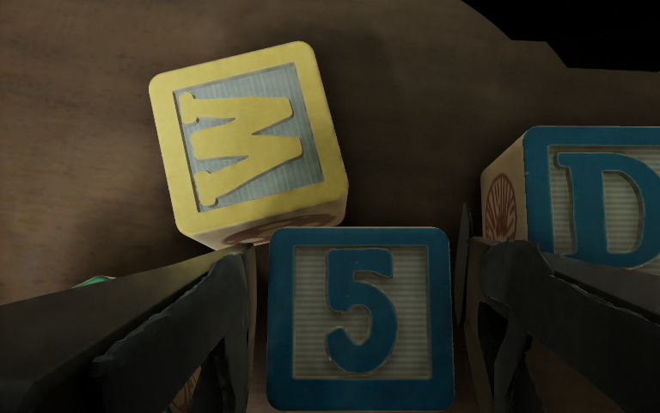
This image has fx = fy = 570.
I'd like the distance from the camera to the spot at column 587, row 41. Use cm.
1.6
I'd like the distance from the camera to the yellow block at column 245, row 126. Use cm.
9.9
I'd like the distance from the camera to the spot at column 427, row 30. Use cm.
13.5
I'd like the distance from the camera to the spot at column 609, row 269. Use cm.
6.4
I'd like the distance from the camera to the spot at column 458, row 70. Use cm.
13.3
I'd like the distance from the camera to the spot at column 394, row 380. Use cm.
9.1
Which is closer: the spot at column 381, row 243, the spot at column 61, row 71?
spot at column 381, row 243
